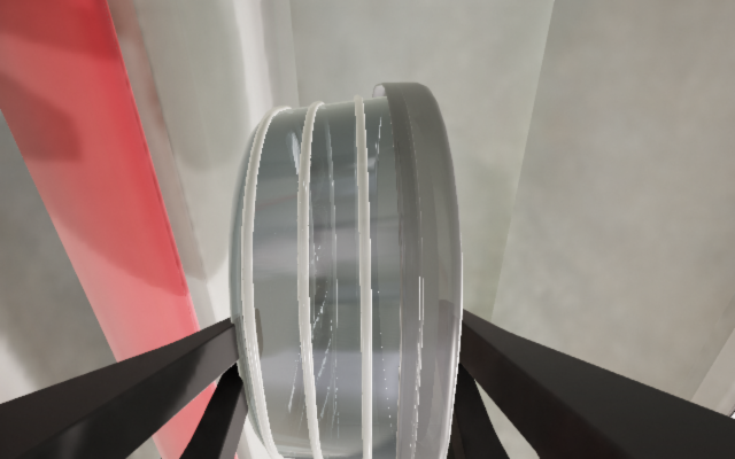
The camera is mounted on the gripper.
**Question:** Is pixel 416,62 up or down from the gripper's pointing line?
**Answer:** Up.

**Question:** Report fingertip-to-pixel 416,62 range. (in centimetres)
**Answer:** 38.0cm.

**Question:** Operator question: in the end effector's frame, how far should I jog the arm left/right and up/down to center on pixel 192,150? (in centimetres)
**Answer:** Left: 7.7cm, up: 3.9cm.

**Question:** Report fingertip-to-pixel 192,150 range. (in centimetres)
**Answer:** 11.8cm.

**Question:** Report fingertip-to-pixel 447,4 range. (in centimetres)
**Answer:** 40.0cm.

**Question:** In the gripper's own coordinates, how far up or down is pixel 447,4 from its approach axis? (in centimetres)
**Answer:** Up: 15.4cm.

